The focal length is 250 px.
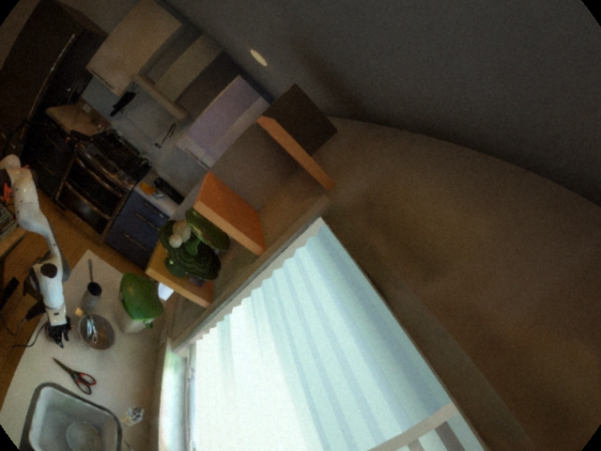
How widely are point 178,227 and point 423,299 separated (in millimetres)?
862

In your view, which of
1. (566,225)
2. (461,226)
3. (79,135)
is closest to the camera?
(566,225)

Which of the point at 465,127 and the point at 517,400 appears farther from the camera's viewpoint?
the point at 465,127

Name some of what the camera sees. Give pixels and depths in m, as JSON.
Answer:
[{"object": "compost bin", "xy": [143, 304], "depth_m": 0.979}, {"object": "drawer", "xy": [144, 225], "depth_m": 2.228}, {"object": "mixing bowl", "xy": [105, 341], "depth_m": 0.830}, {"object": "oven door", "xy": [90, 212], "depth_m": 1.902}]

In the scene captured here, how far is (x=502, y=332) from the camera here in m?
0.265

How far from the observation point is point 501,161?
42.4 cm

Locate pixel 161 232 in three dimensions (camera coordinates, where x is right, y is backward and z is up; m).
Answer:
(-0.523, -0.830, -0.026)

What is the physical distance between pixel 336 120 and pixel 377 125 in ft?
1.344

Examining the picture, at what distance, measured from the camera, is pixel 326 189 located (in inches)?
35.34

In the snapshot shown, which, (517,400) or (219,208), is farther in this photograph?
(219,208)

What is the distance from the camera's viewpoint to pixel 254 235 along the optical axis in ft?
3.079

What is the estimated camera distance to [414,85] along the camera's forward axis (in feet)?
1.680

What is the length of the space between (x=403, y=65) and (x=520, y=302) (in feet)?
1.821

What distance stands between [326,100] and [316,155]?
1.080 ft

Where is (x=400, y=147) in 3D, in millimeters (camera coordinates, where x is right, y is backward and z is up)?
(324, -733, 254)

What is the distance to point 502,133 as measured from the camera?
14.37 inches

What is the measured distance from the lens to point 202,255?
982mm

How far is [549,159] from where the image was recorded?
11.01 inches
